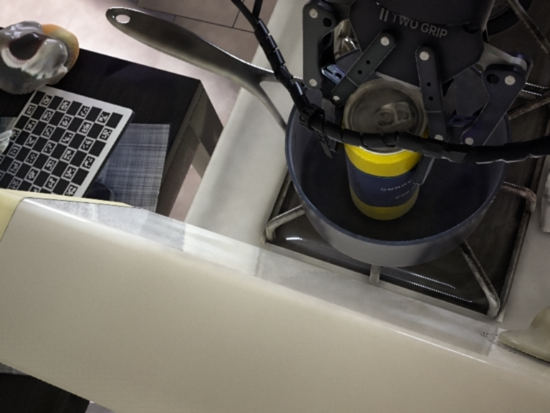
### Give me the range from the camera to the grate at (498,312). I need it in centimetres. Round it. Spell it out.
fifty-three centimetres

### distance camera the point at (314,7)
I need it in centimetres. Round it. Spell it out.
thirty-nine centimetres

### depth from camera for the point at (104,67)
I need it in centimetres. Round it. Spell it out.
eighty-seven centimetres

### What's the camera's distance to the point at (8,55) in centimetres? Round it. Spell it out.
eighty-three centimetres

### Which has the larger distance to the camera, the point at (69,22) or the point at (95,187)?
the point at (69,22)

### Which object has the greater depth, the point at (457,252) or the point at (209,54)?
the point at (457,252)

